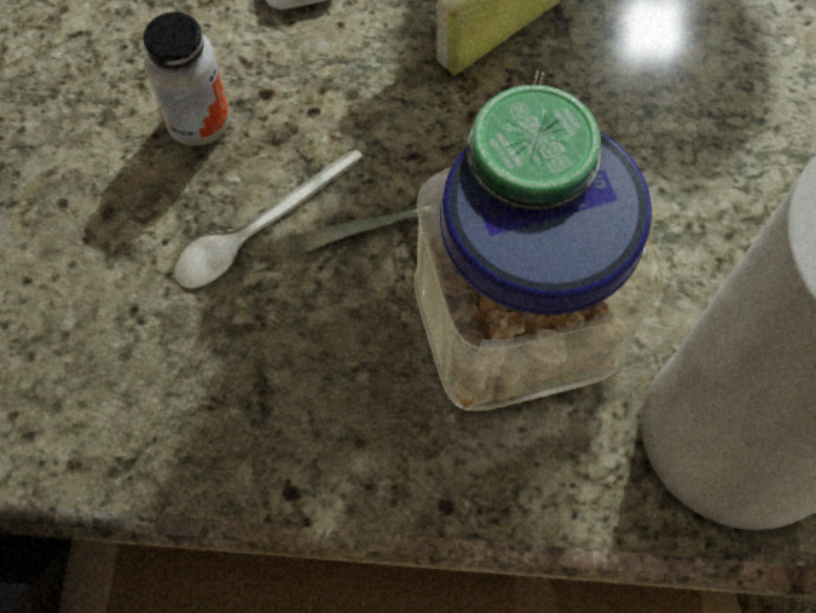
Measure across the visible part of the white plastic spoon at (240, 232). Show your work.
Real span: about 15.7 cm
Edges: (177, 280), (344, 155)
Span in pixels = sqrt((344 - 177)^2 + (280 - 155)^2) = 209 px
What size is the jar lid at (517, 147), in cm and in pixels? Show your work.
Real span: about 7.2 cm
Edges: (467, 147), (600, 147)
Span in pixels = 600 - 467 = 133 px
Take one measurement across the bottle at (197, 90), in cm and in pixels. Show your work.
Real span: about 4.9 cm
Edges: (157, 102), (221, 84)
Span in pixels = sqrt((221 - 157)^2 + (102 - 84)^2) = 66 px
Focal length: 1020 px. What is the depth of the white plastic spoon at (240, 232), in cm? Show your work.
Depth = focal length * real span / span in pixels = 1020 * 15.7 / 209 = 76.6 cm
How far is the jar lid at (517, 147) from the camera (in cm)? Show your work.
Depth = focal length * real span / span in pixels = 1020 * 7.2 / 133 = 55.2 cm
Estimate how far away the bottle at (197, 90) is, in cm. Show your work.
Depth = focal length * real span / span in pixels = 1020 * 4.9 / 66 = 75.7 cm
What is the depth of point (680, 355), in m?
0.600
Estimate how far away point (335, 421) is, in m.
0.693
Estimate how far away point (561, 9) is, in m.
0.835
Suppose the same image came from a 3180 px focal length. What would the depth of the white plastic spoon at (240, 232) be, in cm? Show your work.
Depth = focal length * real span / span in pixels = 3180 * 15.7 / 209 = 238.9 cm
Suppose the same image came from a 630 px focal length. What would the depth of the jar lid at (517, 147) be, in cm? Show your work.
Depth = focal length * real span / span in pixels = 630 * 7.2 / 133 = 34.1 cm
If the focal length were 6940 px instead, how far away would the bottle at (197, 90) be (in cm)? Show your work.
Depth = focal length * real span / span in pixels = 6940 * 4.9 / 66 = 515.2 cm
